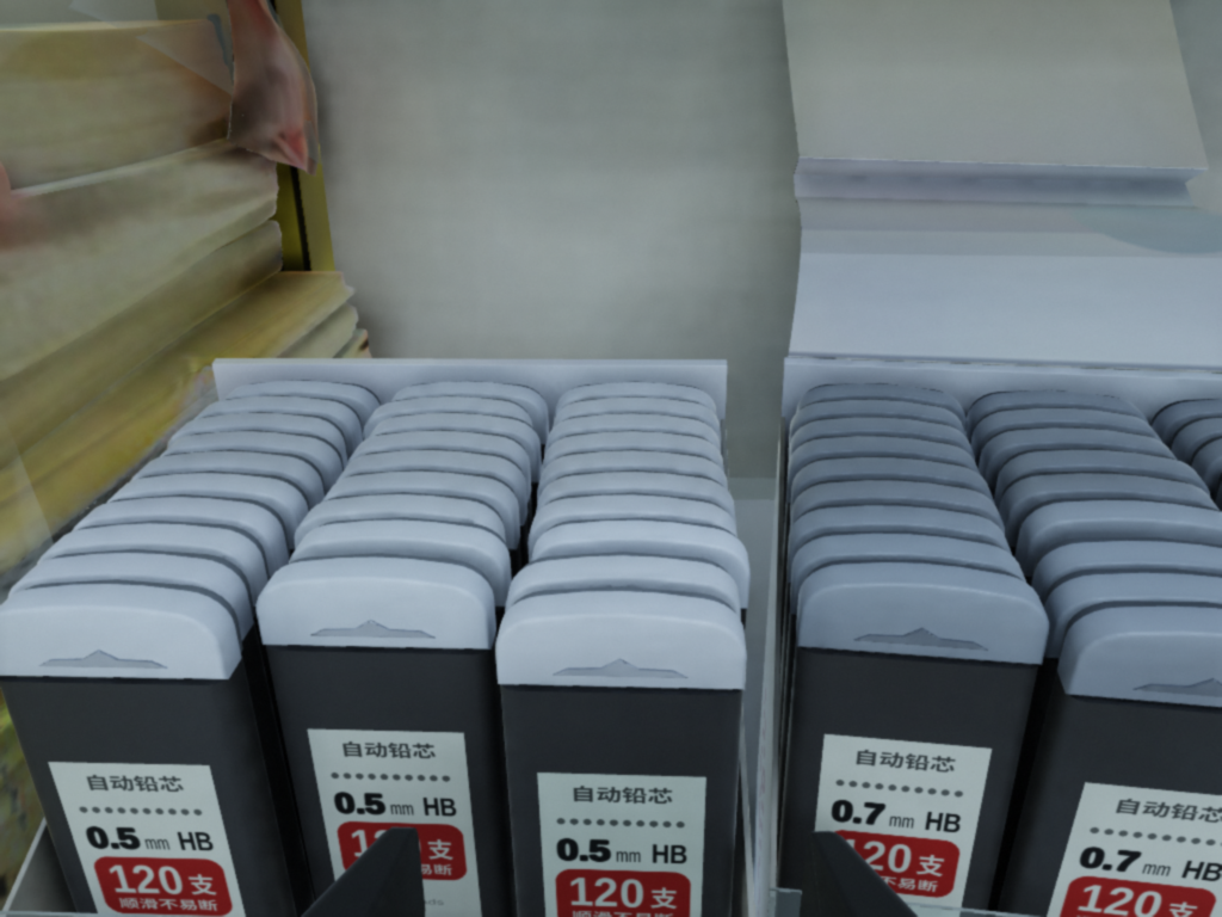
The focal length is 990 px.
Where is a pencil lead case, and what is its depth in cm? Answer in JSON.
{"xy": [645, 781], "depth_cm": 13.8}
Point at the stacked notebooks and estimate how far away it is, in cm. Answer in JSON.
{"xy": [143, 333], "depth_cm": 24.0}
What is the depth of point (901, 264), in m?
0.222
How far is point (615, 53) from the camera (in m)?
0.356
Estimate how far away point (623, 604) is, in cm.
12.9
